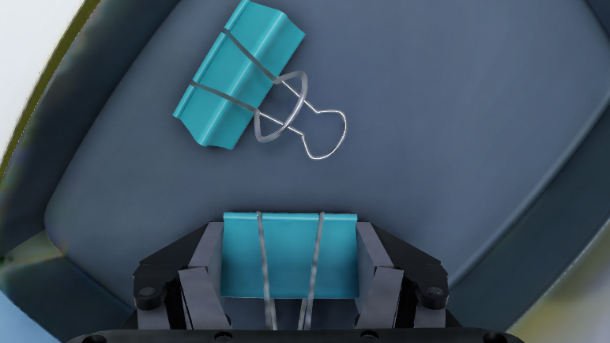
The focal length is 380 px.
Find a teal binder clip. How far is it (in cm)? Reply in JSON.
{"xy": [261, 261], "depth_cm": 13.8}
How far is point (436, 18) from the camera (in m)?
0.129
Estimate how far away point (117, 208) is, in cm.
15.4
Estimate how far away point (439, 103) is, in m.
0.140
